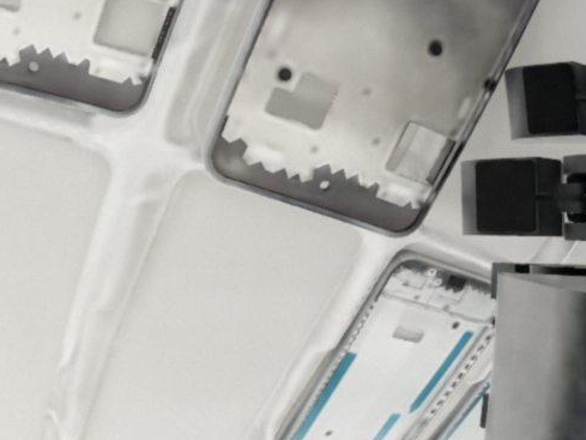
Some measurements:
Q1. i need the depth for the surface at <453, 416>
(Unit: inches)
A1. 10.7 inches

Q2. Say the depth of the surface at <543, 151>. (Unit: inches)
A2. 8.1 inches

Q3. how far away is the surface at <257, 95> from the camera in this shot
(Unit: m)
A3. 0.144 metres

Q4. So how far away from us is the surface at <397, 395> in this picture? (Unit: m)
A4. 0.253 metres

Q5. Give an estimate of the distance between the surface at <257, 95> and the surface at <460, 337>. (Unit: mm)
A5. 163 millimetres

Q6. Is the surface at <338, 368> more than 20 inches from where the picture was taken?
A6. no

